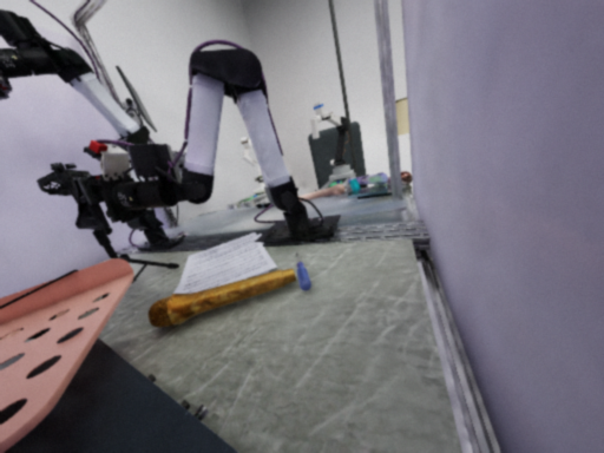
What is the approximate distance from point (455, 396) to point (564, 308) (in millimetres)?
153

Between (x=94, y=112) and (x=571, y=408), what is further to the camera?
(x=94, y=112)

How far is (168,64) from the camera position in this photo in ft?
4.455

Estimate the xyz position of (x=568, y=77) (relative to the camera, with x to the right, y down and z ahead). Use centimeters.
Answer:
(9.6, -5.4, 7.4)

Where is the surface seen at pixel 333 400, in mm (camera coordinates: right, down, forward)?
(29, 160, 188)

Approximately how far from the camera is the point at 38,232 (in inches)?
28.65

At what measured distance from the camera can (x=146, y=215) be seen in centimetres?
73.6

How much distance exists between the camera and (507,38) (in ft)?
0.347

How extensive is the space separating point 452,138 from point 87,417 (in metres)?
0.431

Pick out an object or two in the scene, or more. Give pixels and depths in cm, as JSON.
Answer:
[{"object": "gold microphone", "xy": [197, 301], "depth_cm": 33.2}]

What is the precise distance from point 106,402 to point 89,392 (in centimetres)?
3.6

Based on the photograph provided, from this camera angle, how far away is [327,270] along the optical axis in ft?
1.263

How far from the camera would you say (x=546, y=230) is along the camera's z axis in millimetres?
92

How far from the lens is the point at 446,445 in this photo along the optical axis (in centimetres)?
14.6

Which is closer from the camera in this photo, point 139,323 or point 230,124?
point 139,323

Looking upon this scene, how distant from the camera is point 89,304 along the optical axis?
263mm

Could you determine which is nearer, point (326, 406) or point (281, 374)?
point (326, 406)

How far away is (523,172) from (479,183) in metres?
0.058
